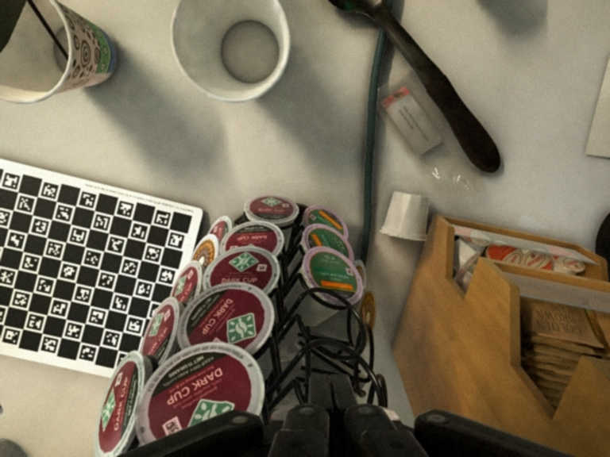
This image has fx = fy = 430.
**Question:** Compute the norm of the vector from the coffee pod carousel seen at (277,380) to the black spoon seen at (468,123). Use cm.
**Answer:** 32.0 cm

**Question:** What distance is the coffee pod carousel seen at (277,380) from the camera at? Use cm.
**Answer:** 21.6 cm

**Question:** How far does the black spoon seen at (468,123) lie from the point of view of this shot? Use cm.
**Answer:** 41.9 cm

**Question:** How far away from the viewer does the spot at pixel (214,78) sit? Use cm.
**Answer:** 37.1 cm

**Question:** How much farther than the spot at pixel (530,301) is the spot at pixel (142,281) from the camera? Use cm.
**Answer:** 12.8 cm

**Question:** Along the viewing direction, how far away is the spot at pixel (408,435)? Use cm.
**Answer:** 9.7 cm

